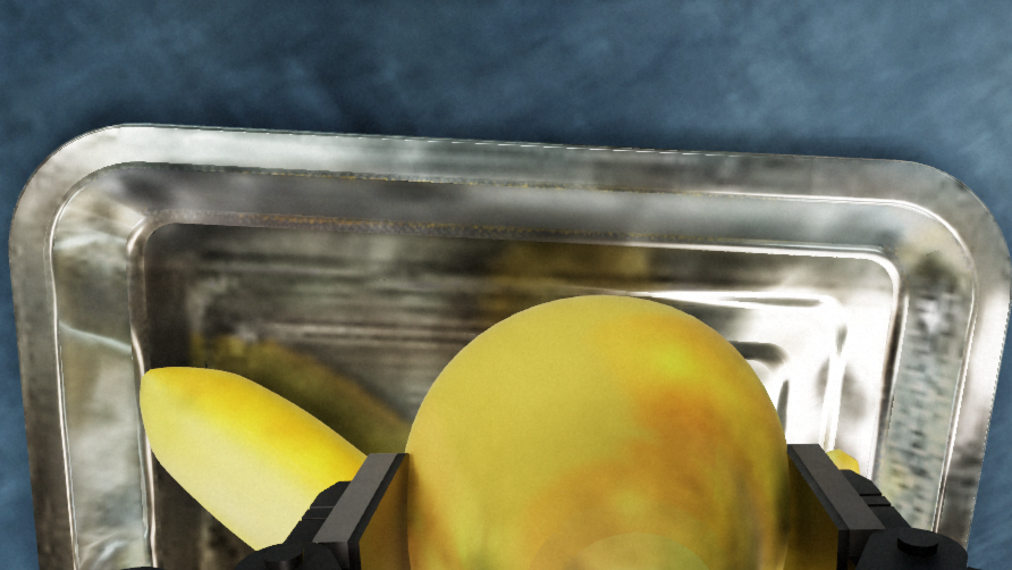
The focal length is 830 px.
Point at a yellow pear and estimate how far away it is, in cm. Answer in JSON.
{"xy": [624, 469], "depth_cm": 10.7}
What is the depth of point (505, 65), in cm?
21.8
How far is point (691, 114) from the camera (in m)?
0.22
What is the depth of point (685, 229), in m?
0.22
